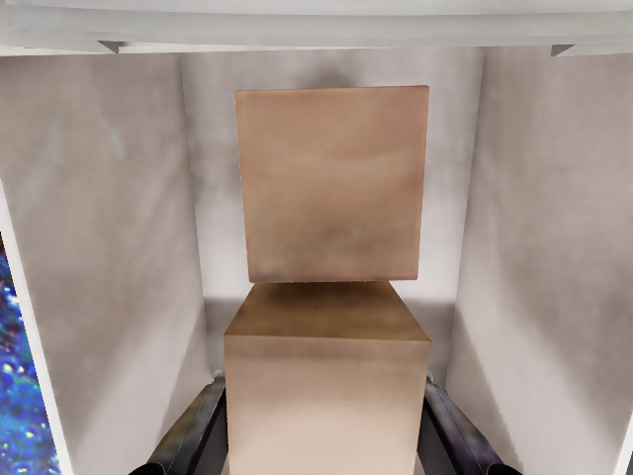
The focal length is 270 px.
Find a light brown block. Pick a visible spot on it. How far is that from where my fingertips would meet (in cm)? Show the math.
Where the fingertips would meet: at (321, 378), depth ≈ 10.4 cm
Light brown block: at (351, 221), depth ≈ 8.4 cm
Ahead = object depth − fingertip depth = 8.4 − 10.4 = -2.0 cm
Right of the fingertips ≈ 0.9 cm
Down from the fingertips ≈ -6.0 cm
Straight-line distance = √(ahead² + right² + down²) = √((-2.0)² + 0.9² + (-6.0)²) = 6.4 cm
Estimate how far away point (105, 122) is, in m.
0.083
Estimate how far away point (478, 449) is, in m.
0.067
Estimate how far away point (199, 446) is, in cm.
6.7
